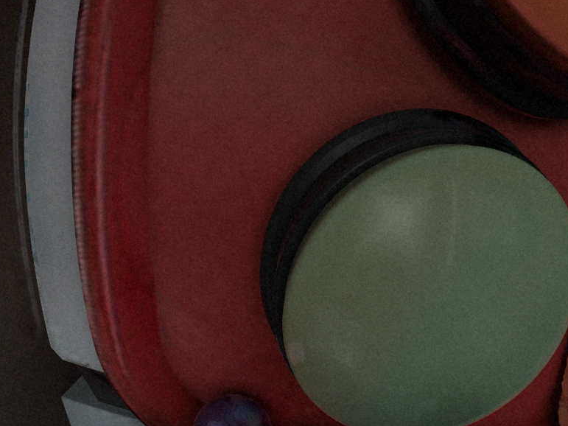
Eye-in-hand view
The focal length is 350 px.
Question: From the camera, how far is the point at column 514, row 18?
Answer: It's about 5.4 centimeters away.

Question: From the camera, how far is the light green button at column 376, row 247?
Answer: It's about 5.8 centimeters away.

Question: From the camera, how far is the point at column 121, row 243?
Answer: It's about 9.5 centimeters away.

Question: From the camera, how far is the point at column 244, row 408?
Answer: It's about 9.6 centimeters away.

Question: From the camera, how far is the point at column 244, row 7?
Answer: It's about 8.6 centimeters away.

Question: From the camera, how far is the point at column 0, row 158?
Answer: It's about 10.7 centimeters away.

